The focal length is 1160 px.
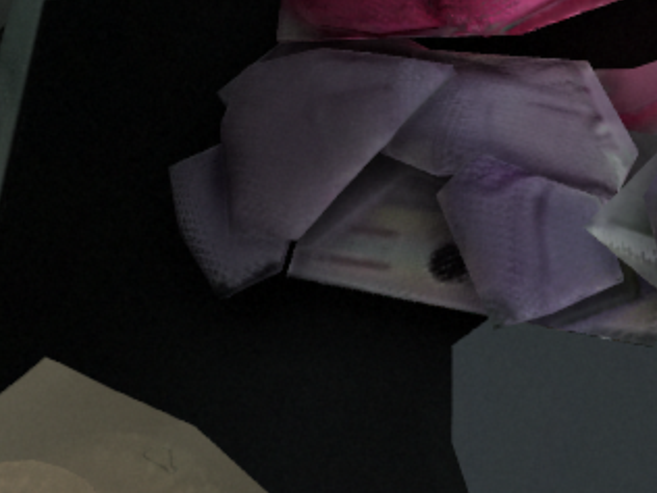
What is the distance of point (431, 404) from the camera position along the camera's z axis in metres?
0.233

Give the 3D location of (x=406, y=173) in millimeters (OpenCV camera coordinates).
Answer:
(17, -16, 248)

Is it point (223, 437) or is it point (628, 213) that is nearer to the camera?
point (628, 213)

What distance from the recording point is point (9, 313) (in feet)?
0.883

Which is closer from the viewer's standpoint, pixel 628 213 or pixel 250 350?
pixel 628 213

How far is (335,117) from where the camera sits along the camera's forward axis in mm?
242

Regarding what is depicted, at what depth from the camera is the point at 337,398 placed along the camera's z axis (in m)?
0.239

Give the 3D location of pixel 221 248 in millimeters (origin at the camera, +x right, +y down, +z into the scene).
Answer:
(-23, 0, 248)

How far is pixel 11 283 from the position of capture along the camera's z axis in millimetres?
273

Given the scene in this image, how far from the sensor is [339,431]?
0.773 feet

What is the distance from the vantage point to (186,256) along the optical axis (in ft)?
0.867

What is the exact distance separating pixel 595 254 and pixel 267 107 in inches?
3.10

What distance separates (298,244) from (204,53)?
0.069m

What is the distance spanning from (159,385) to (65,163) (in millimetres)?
67

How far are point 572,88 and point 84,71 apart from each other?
0.128 metres

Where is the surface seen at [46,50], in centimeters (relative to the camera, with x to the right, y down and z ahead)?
(-7.3, -5.1, 30.4)

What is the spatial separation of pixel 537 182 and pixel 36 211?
0.124 meters

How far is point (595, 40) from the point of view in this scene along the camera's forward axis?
10.40 inches

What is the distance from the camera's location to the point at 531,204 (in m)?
0.221

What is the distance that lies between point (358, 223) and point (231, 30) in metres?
0.075
